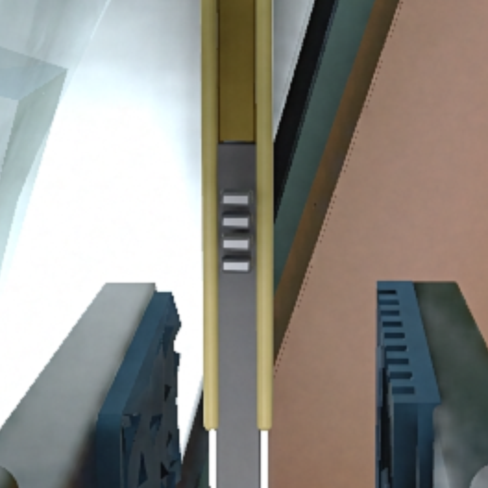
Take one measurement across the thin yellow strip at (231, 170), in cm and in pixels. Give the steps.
Real size ~ 1.1 cm
Opposite edges: (201, 170), (273, 170)
Size in pixels = 273 - 201 = 72 px
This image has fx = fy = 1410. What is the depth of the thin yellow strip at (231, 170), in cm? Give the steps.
Depth = focal length * real size / size in pixels = 1410 * 1.1 / 72 = 21.5 cm
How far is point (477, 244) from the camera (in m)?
0.720
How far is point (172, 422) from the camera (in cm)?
15.2
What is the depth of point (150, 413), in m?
0.135
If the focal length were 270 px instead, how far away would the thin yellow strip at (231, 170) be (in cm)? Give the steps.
Depth = focal length * real size / size in pixels = 270 * 1.1 / 72 = 4.1 cm
